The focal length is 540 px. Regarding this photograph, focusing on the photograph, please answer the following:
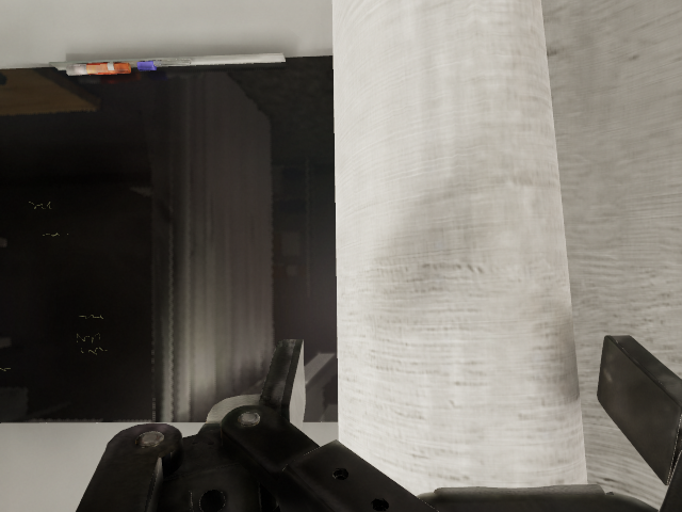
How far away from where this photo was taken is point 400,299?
0.532ft

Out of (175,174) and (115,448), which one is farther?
(175,174)

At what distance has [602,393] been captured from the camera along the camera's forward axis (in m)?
0.15

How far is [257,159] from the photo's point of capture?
133.4 cm

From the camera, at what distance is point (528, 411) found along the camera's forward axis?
0.477 feet

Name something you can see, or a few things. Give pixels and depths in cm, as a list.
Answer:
- purple-blue marker (149, 65): 132.7 cm
- orange marker (125, 66): 133.9 cm

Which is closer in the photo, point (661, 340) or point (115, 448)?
point (115, 448)

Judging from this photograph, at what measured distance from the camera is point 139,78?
4.503 ft

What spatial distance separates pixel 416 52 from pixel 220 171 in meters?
1.24

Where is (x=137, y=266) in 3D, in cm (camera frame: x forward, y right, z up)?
(135.0, -50.6, -2.5)

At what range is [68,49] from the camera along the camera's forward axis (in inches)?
55.96

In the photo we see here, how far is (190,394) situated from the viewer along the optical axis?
52.09 inches

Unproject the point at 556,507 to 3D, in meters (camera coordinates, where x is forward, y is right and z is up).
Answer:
(0.090, 0.036, -0.042)

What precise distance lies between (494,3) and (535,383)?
0.346 ft

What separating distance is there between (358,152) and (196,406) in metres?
1.26

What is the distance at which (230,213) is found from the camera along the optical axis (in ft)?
4.38

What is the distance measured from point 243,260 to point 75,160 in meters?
0.51
